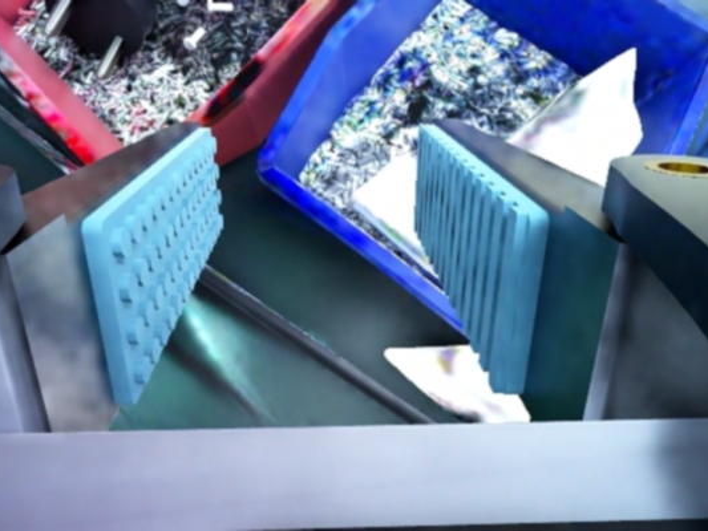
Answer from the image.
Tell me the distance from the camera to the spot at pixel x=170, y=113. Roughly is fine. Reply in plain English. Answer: It's about 19 cm away.
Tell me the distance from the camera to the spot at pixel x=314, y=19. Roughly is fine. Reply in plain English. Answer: It's about 16 cm away.
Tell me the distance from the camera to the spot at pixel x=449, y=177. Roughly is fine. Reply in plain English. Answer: It's about 8 cm away.
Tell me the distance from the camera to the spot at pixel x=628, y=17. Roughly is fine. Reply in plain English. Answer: It's about 18 cm away.
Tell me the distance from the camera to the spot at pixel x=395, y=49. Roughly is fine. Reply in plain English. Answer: It's about 20 cm away.
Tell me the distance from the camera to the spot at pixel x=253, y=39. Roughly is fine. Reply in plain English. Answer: It's about 20 cm away.
